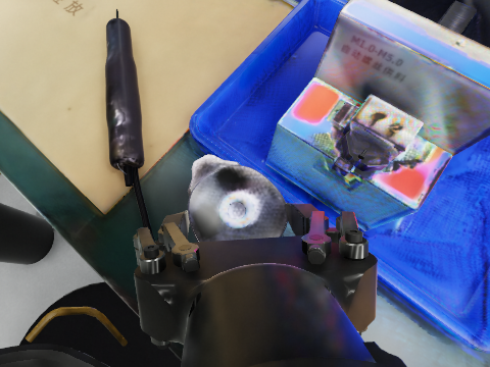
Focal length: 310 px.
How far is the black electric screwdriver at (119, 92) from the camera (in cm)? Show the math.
Physical size: about 3.6 cm
Opposite edges: (105, 93), (138, 91)
Apparent size = sqrt((138 - 105)^2 + (93 - 91)^2) = 33 px
Depth = focal length * physical size / apparent size = 310 * 3.6 / 33 = 33.8 cm
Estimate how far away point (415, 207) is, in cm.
22.3
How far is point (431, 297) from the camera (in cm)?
28.0
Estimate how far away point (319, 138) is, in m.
0.24
